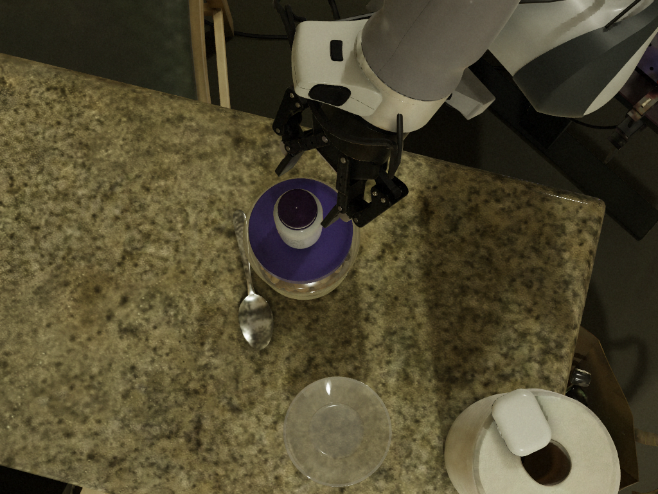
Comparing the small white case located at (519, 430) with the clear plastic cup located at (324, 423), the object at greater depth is the clear plastic cup.
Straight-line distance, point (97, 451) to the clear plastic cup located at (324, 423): 0.3 m.
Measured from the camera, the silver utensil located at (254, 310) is 1.4 m away.
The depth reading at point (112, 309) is 1.4 m.
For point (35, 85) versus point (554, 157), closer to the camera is point (35, 85).
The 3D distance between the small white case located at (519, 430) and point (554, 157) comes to 1.3 m.
